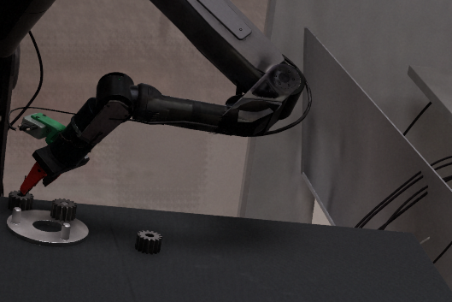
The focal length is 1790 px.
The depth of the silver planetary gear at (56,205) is 10 feet.
